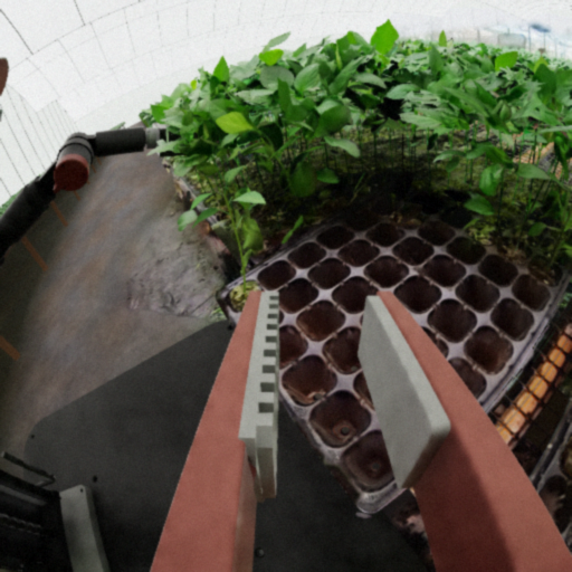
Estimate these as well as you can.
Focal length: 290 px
Input: Need the farther of the slender seedling seen at (188, 217) and point (314, 421) from the camera.
A: point (314, 421) B: the slender seedling seen at (188, 217)
Output: B
Input: Need the farther of point (492, 254) and point (389, 228) from the camera.
A: point (389, 228) B: point (492, 254)
Output: A
Input: Need the farther of point (294, 293) and point (351, 335) from the camera.
A: point (294, 293) B: point (351, 335)
Output: A
Input: Can you tell how far point (423, 291) is from the camera?
A: 1053 mm B: 535 mm C: 138 mm D: 272 mm
Output: D
Input: Estimate how far from the lens point (120, 491) is.
A: 306 mm B: 139 mm
Output: A
